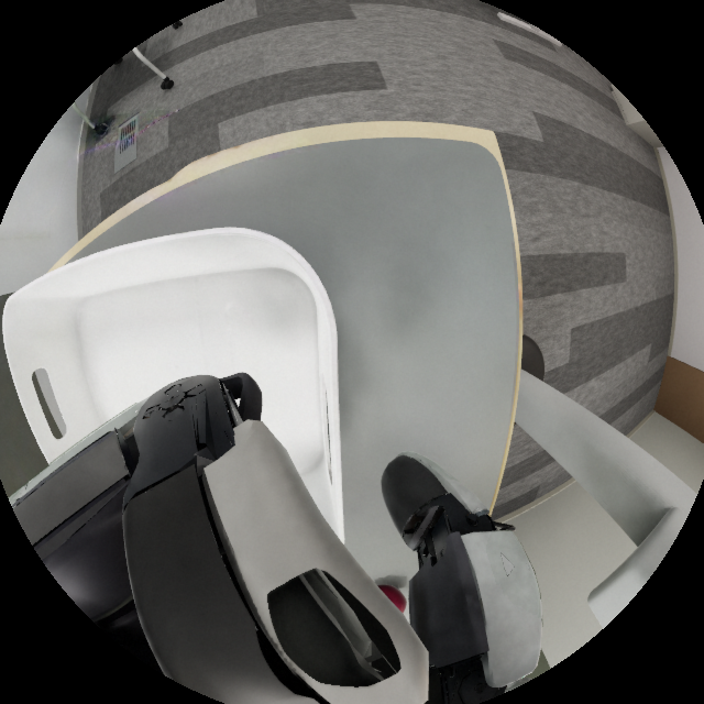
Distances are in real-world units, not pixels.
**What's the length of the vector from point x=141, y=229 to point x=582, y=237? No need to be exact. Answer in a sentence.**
The estimated distance from point x=582, y=237 to point x=141, y=229 is 174 cm.

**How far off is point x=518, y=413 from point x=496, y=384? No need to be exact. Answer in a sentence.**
In the real scene, point x=496, y=384 and point x=518, y=413 are separated by 74 cm, point to point.

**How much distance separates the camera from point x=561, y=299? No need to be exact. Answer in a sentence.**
In camera coordinates, point x=561, y=299 has a depth of 102 cm.

